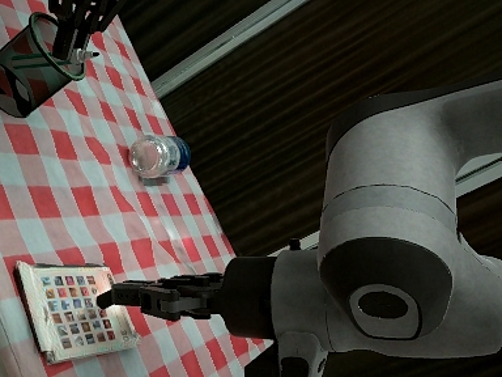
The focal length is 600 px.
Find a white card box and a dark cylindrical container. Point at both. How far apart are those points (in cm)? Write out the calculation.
White card box: at (51, 316), depth ≈ 59.0 cm
Dark cylindrical container: at (32, 73), depth ≈ 67.3 cm
Offset in the image plane ≈ 25.5 cm
Depth offset = 67.3 − 59.0 = 8.3 cm
Straight-line distance = √(offset in the image plane² + depth offset²) = √(25.5² + 8.3²) = 26.8 cm
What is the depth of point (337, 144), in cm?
48.0
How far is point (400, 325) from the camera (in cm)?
42.5
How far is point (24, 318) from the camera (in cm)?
57.3
